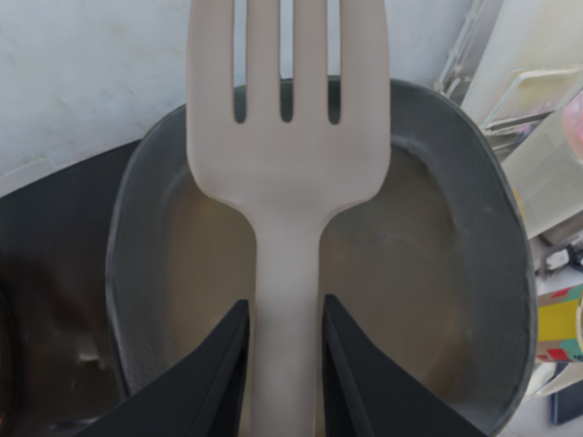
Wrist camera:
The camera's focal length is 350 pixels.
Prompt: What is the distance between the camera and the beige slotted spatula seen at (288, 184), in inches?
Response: 5.0 inches

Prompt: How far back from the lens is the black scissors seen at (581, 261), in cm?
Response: 33.7 centimeters

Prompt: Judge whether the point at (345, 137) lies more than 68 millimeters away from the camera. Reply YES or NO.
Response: YES

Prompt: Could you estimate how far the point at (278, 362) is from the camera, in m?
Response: 0.100 meters

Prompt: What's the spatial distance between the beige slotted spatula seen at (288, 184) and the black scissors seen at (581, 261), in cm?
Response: 42.9 centimeters

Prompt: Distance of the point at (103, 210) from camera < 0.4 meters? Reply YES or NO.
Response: YES

